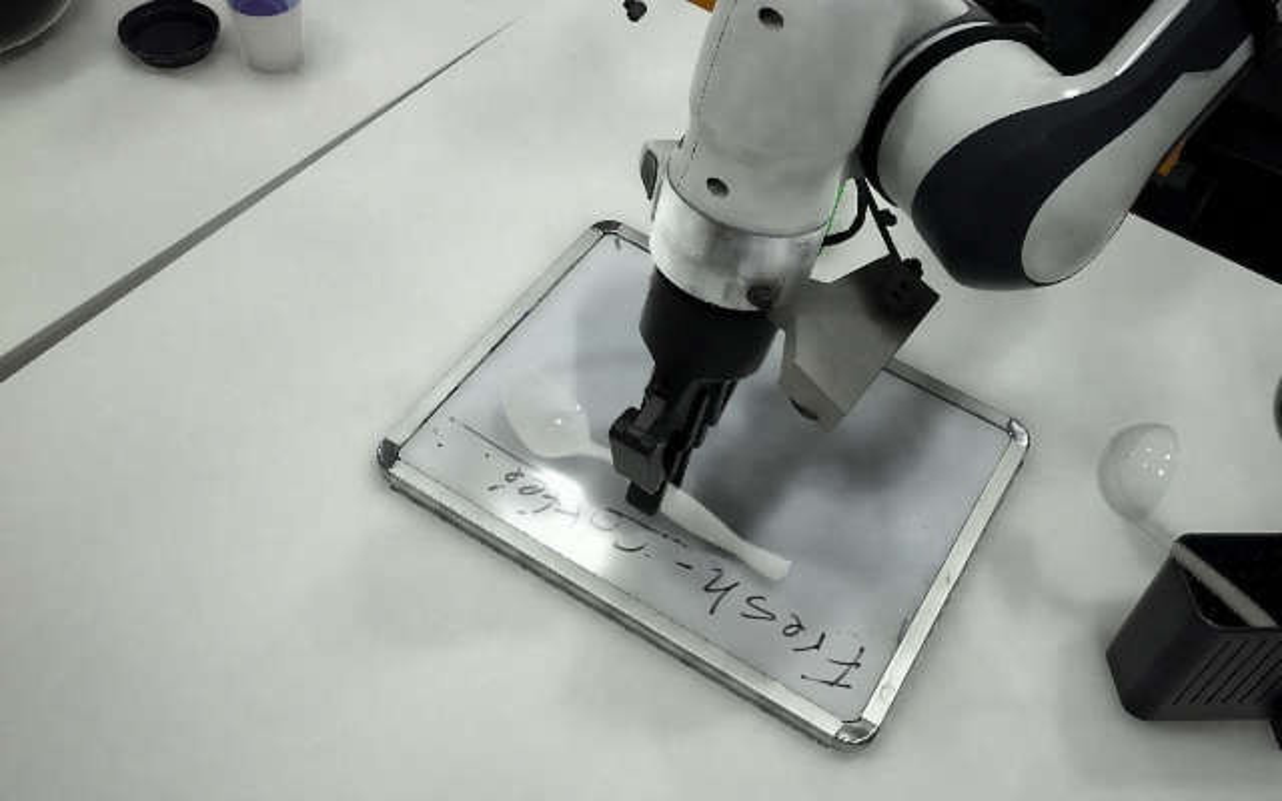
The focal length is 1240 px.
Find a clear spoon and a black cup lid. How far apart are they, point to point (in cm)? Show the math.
Clear spoon: at (549, 429), depth ~ 79.8 cm
Black cup lid: at (181, 21), depth ~ 108.1 cm
Gap in the image plane ~ 49.0 cm
Depth gap = 108.1 - 79.8 = 28.3 cm
Straight-line distance = sqrt(gap in the image plane**2 + depth gap**2) = sqrt(49.0**2 + 28.3**2) = 56.6 cm
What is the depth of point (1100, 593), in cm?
79.0
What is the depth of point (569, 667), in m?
0.729
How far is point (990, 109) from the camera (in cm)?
55.1
